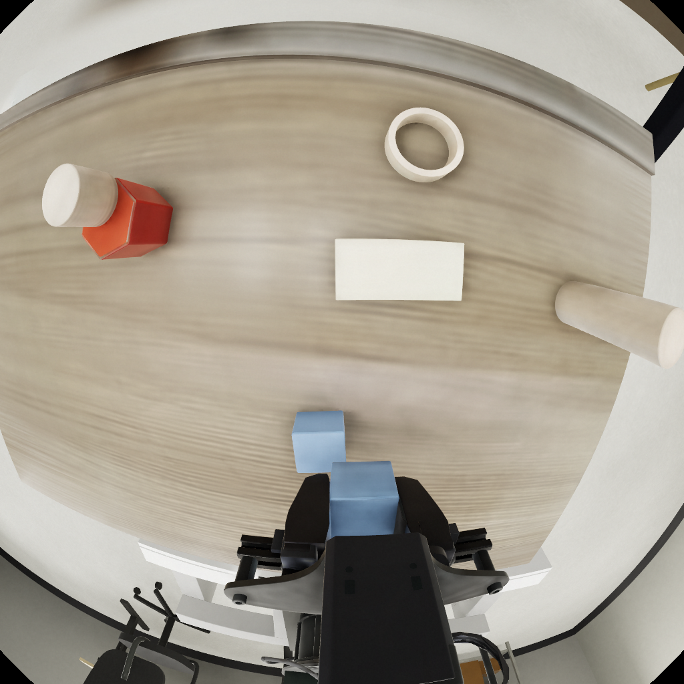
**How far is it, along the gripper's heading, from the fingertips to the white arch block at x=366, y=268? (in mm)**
Something like 25mm.

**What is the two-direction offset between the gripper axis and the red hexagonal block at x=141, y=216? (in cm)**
It's 11cm left and 13cm up.

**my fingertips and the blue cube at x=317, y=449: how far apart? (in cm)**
My estimate: 4cm.

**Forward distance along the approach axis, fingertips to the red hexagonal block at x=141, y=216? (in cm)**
Around 2cm to go.

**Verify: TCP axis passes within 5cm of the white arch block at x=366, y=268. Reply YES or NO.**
NO

